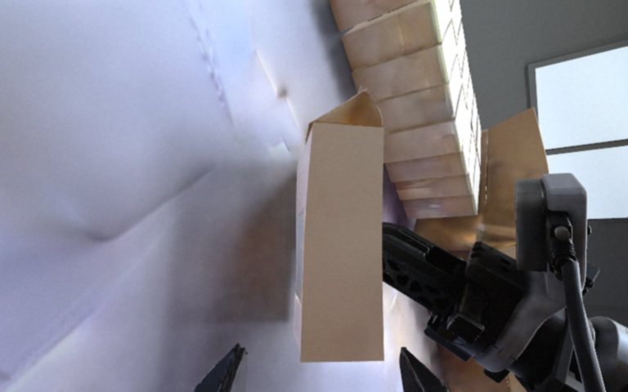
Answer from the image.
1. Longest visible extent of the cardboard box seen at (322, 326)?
4.6 inches
